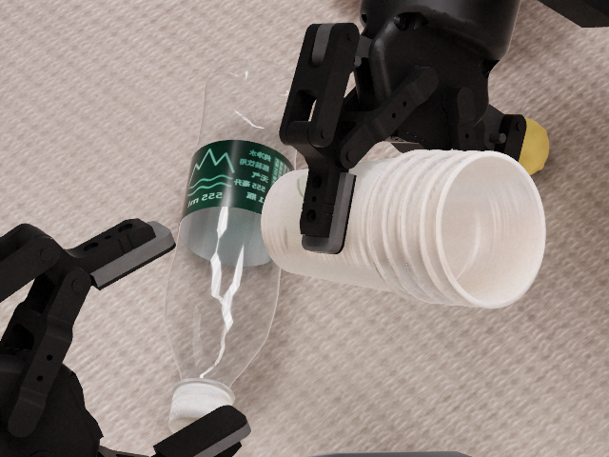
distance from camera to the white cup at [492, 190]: 0.928 metres
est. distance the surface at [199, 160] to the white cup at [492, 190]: 0.232 metres
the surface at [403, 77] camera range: 0.933 metres
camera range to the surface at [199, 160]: 1.106 metres
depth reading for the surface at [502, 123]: 0.988 metres
